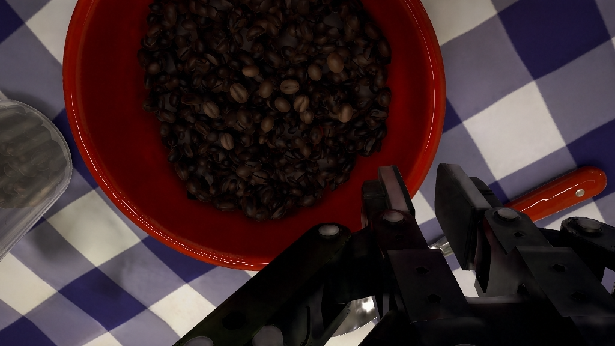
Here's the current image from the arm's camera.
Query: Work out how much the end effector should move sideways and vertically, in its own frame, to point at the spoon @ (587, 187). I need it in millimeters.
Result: right: 114 millimeters, down: 36 millimeters
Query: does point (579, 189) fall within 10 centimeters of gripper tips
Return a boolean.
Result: false
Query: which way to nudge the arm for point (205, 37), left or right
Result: left
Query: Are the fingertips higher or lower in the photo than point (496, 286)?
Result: higher
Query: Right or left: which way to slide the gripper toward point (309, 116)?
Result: left
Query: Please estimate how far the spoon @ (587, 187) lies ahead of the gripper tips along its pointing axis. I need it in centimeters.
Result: around 7.8 centimeters
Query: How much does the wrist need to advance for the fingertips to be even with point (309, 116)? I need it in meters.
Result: around 0.067 meters
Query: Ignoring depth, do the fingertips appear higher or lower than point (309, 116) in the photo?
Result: lower
